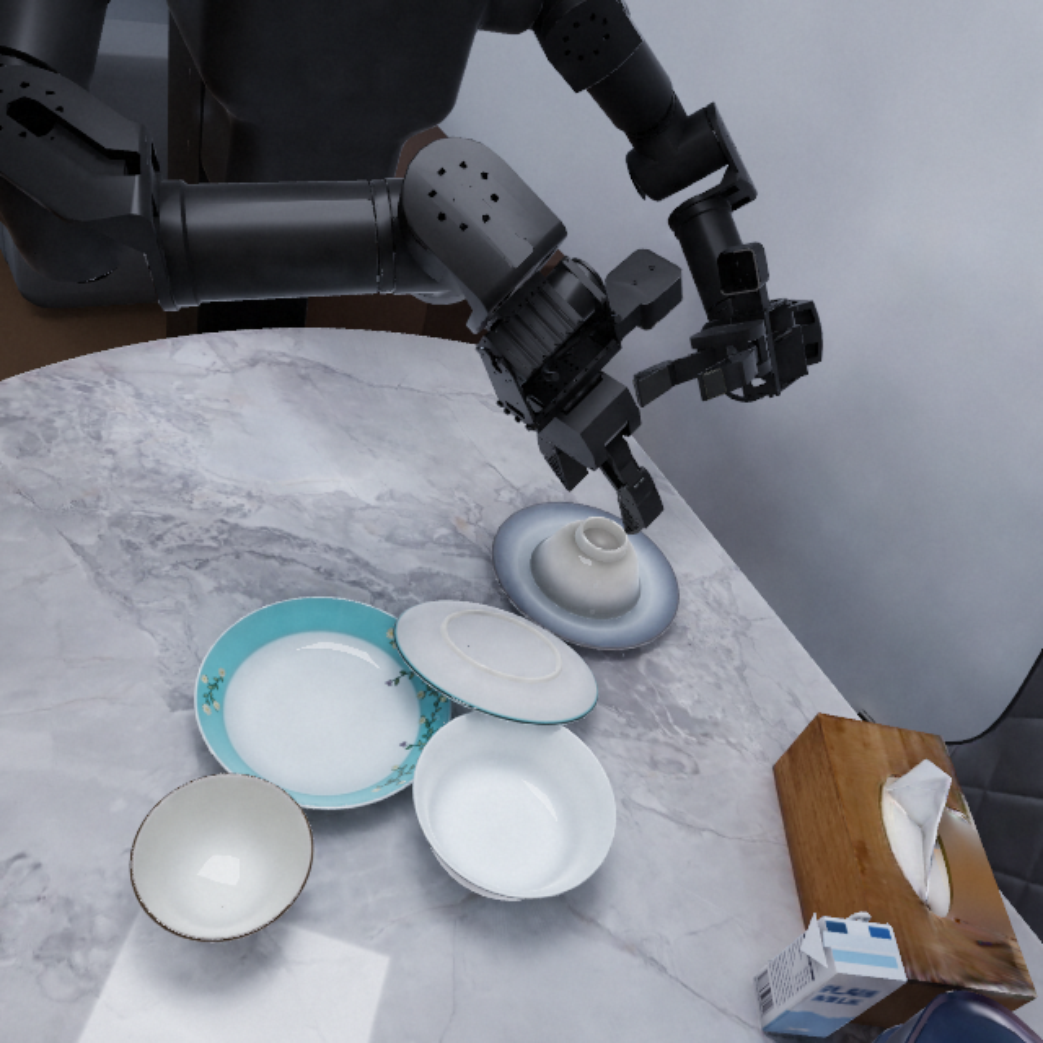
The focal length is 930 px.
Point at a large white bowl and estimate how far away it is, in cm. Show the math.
Position in the image: (494, 827)
Edges: (412, 792), (615, 827)
Apparent span = √((615 − 412)² + (827 − 792)²) = 206 px
True span ≈ 15.7 cm
Distance = focal length × true span / apparent span = 930 × 15.7 / 206 = 70.9 cm
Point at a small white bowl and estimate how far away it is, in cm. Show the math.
Position in the image: (561, 571)
Edges: (562, 526), (614, 617)
Apparent span = √((614 − 562)² + (617 − 526)²) = 105 px
True span ≈ 10.5 cm
Distance = focal length × true span / apparent span = 930 × 10.5 / 105 = 93.0 cm
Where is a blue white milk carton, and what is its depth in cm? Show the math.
Position in the image: (794, 985)
Edges: (798, 937), (853, 1018)
Apparent span = √((853 − 798)² + (1018 − 937)²) = 98 px
True span ≈ 7.2 cm
Distance = focal length × true span / apparent span = 930 × 7.2 / 98 = 68.3 cm
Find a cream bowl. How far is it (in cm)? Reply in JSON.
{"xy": [194, 838], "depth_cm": 64.8}
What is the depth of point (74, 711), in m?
0.719
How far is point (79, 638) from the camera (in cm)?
76.6
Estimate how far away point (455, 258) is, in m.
0.581
